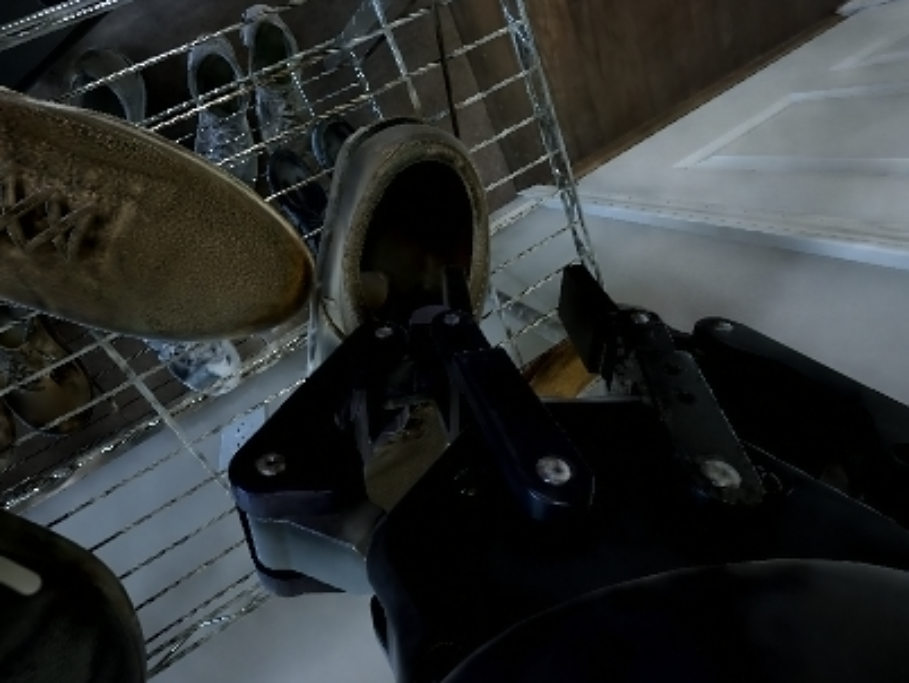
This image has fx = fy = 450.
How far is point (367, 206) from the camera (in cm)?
21.6
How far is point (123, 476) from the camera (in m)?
0.721
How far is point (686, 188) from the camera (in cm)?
73.2
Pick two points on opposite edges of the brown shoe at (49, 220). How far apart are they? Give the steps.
Actual size ≈ 9.3 cm
Opposite edges: (17, 307), (92, 110)
Size in pixels = √((92 - 17)² + (307 - 110)²) = 211 px
